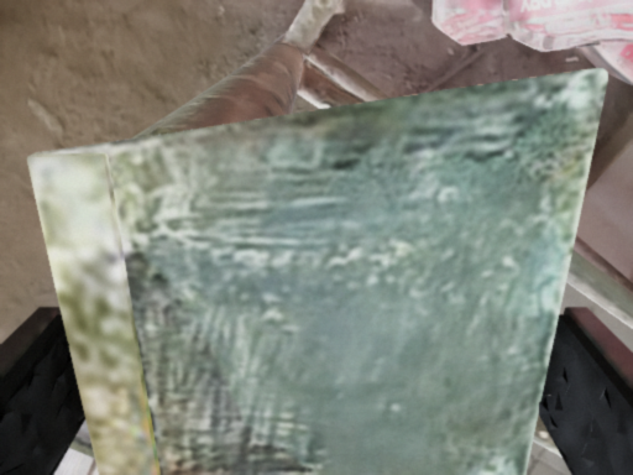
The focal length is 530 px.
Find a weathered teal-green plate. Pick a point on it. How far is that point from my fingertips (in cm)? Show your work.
Where the fingertips would meet: pixel (313, 363), depth ≈ 10.0 cm
Weathered teal-green plate: pixel (284, 231), depth ≈ 8.7 cm
Ahead = object depth - fingertip depth = 8.7 - 10.0 = -1.3 cm
Right of the fingertips ≈ -0.4 cm
Down from the fingertips ≈ -2.5 cm
Straight-line distance = √(ahead² + right² + down²) = √((-1.3)² + (-0.4)² + (-2.5)²) = 2.8 cm
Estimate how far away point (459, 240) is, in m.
0.087
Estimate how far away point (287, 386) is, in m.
0.099
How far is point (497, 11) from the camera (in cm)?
107.0
